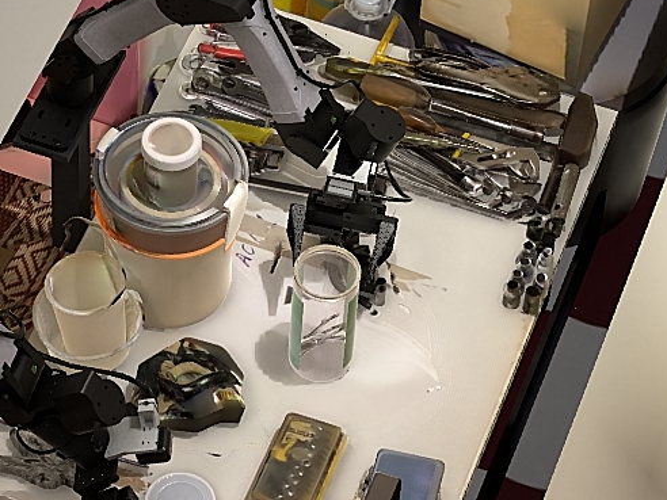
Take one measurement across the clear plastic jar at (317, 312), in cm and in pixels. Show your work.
Actual size ≈ 8.2 cm
Opposite edges: (291, 311), (356, 315)
Size in the image = sqrt((356 - 291)^2 + (315 - 311)^2) = 65 px
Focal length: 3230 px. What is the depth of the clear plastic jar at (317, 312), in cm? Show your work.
Distance from the camera = focal length * actual size / size in the image = 3230 * 8.2 / 65 = 407.5 cm
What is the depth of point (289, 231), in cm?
418.1
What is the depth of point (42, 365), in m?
3.870
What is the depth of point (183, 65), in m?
4.480
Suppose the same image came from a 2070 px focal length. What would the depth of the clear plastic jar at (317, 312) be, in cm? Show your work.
Distance from the camera = focal length * actual size / size in the image = 2070 * 8.2 / 65 = 261.1 cm
